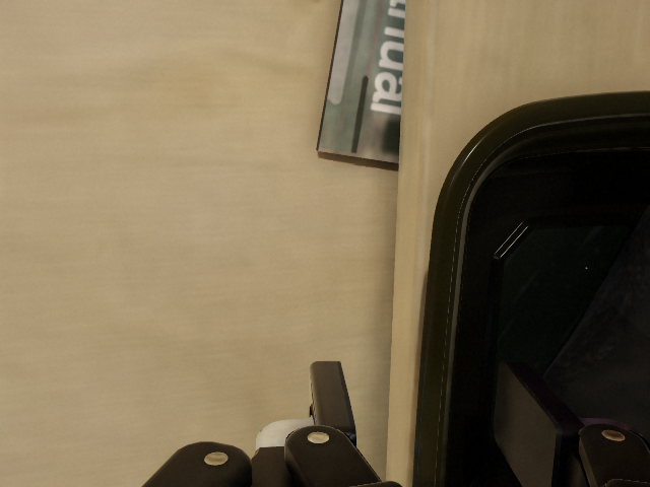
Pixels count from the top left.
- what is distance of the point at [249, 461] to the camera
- ~11.3cm.
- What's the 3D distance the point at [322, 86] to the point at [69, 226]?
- ~9.8cm.
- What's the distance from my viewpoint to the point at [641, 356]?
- ~19.9cm.
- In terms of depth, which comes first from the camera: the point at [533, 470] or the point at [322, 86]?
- The point at [533, 470].
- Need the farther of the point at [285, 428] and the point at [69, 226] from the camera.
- The point at [69, 226].
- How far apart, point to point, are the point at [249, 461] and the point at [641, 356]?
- ~13.8cm.
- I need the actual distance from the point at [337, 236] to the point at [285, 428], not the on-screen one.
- ~12.3cm.
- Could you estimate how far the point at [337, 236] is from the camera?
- ~24.8cm.
